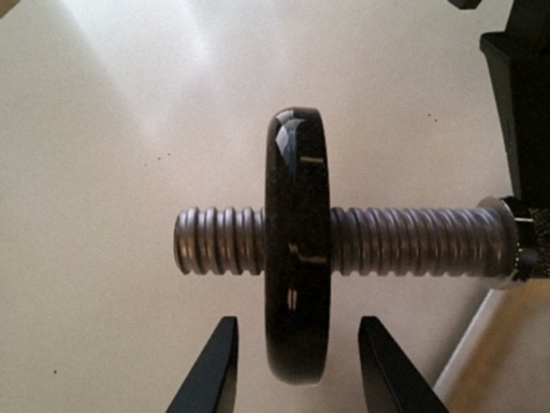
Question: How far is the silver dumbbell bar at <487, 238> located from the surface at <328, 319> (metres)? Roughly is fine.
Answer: About 0.07 metres.

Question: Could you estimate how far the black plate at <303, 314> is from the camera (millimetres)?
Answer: Looks like 99 millimetres.

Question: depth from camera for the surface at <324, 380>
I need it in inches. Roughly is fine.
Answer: Depth: 7 inches.

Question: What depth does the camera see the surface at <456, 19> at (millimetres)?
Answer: It's roughly 288 millimetres from the lens.

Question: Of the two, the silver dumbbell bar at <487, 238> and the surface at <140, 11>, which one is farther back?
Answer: The surface at <140, 11> sits farther back.

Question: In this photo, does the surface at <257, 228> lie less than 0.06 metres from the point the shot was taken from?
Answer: no

